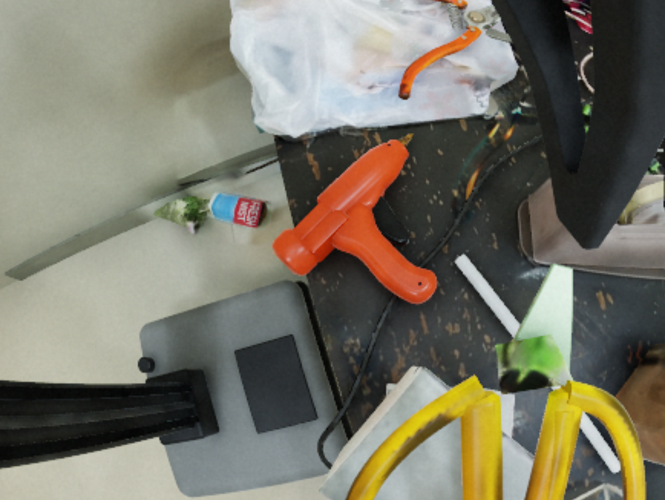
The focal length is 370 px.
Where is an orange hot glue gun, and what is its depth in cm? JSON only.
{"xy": [365, 213], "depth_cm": 29.1}
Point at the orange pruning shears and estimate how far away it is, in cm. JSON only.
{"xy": [478, 16], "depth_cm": 34.7}
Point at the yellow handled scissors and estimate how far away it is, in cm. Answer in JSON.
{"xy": [529, 358], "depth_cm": 9.9}
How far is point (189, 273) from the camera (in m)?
1.044
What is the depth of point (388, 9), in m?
0.353
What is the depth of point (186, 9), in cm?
51.6
